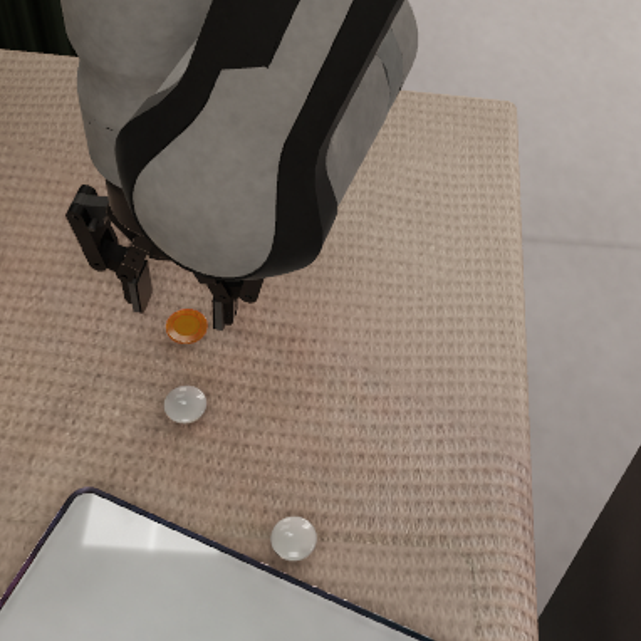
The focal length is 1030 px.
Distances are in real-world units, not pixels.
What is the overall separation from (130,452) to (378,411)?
0.566ft

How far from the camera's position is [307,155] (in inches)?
15.50

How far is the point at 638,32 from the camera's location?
2.110 metres

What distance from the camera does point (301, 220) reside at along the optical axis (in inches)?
16.59

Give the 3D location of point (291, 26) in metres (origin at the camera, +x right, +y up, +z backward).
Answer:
(-0.010, 0.103, -0.352)

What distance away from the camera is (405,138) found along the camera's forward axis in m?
0.888

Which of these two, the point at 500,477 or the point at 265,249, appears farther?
the point at 500,477

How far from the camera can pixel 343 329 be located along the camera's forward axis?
2.524 feet

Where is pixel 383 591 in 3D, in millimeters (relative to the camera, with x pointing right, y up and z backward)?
(40, -168, -657)

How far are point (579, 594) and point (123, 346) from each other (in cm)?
46.0

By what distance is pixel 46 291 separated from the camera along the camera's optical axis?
2.551 ft

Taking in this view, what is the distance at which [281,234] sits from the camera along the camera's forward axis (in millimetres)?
424

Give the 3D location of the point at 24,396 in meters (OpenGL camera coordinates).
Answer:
(-0.205, -0.052, -0.725)

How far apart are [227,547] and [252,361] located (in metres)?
0.143

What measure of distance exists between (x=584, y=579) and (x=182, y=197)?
0.626m

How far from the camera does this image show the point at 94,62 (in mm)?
502

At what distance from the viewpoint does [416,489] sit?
698 mm

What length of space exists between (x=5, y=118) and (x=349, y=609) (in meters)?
0.511

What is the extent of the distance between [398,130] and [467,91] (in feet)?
3.752
